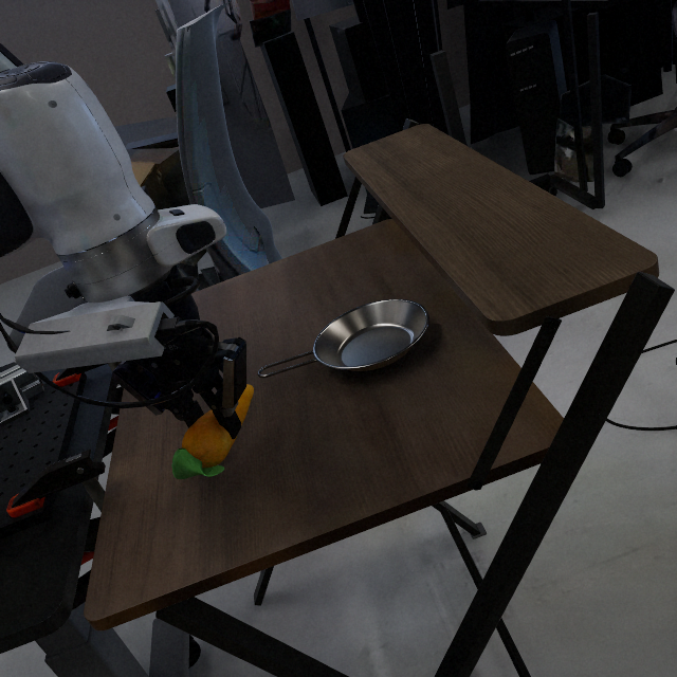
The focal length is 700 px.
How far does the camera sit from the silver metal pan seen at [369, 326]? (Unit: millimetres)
about 847 mm
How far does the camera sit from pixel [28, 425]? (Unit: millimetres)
about 887 mm
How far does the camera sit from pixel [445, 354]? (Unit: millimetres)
about 752 mm
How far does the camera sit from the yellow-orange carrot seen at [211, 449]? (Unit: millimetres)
about 644 mm
